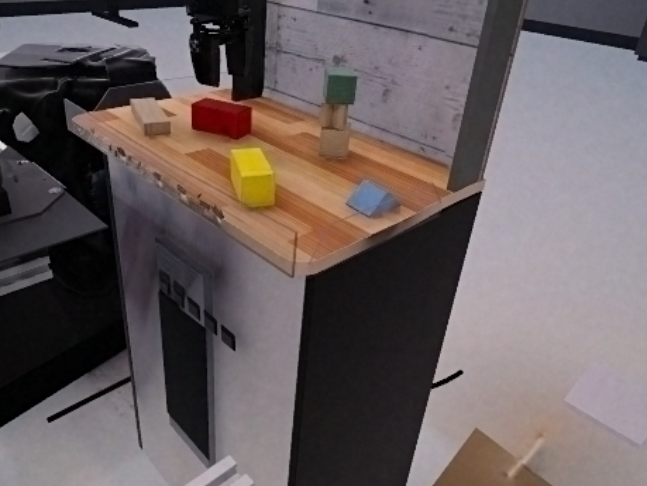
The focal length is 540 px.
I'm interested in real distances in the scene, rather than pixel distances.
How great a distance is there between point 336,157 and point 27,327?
604mm

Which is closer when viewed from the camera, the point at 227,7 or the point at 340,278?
the point at 340,278

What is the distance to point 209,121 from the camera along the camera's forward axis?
22.53 inches

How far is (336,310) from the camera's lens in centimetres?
43.5

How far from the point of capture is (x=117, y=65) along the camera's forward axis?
29.21 inches

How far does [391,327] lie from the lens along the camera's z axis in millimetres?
523

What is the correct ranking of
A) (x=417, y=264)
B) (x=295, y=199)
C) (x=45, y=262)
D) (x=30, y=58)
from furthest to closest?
1. (x=30, y=58)
2. (x=417, y=264)
3. (x=295, y=199)
4. (x=45, y=262)

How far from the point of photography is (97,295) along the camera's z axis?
0.931 metres

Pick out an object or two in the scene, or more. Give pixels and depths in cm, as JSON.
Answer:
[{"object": "plain wood cube", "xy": [336, 142], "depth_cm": 54.1}, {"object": "red block", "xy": [230, 121], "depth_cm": 56.2}, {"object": "yellow block", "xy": [255, 193], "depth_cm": 43.6}, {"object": "green cube", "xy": [340, 81], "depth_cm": 50.7}]

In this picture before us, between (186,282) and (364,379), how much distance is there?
197 millimetres

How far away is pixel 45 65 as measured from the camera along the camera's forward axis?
0.719 m

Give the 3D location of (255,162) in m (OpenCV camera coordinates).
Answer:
(-0.057, -0.068, 0.450)

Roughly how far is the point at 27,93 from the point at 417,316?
576 millimetres

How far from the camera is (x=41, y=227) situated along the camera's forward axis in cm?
35.8

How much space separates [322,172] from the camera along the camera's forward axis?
51.9 cm

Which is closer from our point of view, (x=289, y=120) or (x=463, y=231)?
(x=463, y=231)

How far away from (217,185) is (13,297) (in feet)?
1.673

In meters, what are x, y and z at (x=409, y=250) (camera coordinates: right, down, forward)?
(0.076, 0.006, 0.482)
